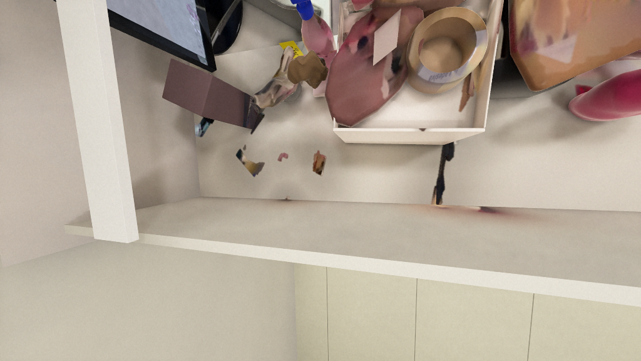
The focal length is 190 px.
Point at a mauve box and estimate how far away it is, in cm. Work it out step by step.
Location: (184, 90)
Edges: (202, 116), (218, 78)
Apparent size = sqrt((218 - 202)^2 + (116 - 78)^2) = 41 px
Real size ≈ 8.9 cm
Depth = focal length * real size / apparent size = 190 * 8.9 / 41 = 41.2 cm
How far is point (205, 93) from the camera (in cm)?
40.6
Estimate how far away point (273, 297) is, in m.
1.189
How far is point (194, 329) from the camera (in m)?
0.660
